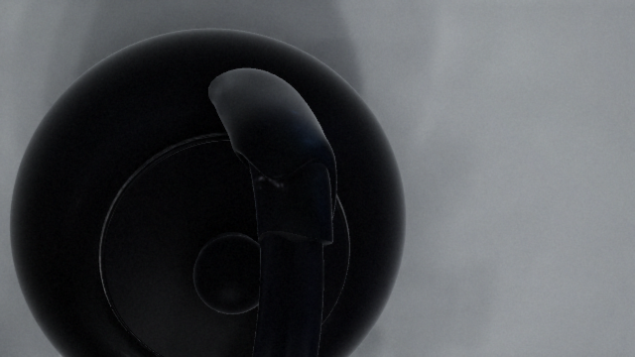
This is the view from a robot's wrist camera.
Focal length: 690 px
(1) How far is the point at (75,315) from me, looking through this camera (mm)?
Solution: 201 mm
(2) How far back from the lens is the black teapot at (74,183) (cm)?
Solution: 19.5 cm
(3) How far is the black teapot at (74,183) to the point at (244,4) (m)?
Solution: 0.113 m
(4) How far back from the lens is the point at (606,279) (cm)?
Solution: 33.6 cm
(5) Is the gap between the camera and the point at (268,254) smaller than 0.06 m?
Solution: no
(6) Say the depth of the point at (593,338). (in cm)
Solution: 34.1 cm
